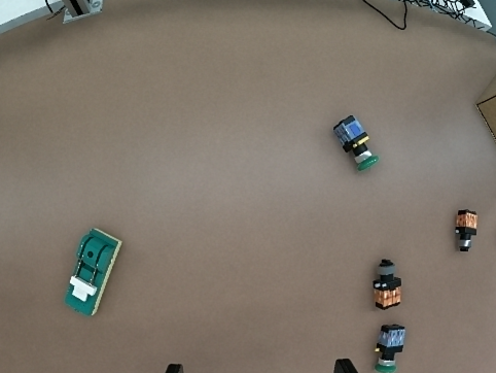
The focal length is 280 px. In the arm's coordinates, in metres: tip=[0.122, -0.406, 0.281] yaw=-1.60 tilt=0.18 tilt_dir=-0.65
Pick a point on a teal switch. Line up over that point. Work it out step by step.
Teal switch: at (94, 265)
Where the gripper would land: (227, 276)
Error right in the image ≈ -0.181 m
Error up in the image ≈ 0.017 m
Image right, in the arm's axes = (cos(yaw), sin(yaw)) = (cos(-1.60), sin(-1.60)) = (-0.029, -1.000)
Image up, in the arm's axes = (-sin(yaw), cos(yaw)) = (1.000, -0.029)
Move = error right × image right + error up × image up = -0.181 × (-0.029, -1.000) + 0.017 × (1.000, -0.029) = (0.022, 0.181) m
New position = tip + move = (0.122, -0.406) + (0.022, 0.181) = (0.144, -0.225) m
Distance to move = √(0.022² + 0.181²) = 0.182 m
Lined up before the move (within 0.02 m)? 0.182 ≥ 0.02, so no
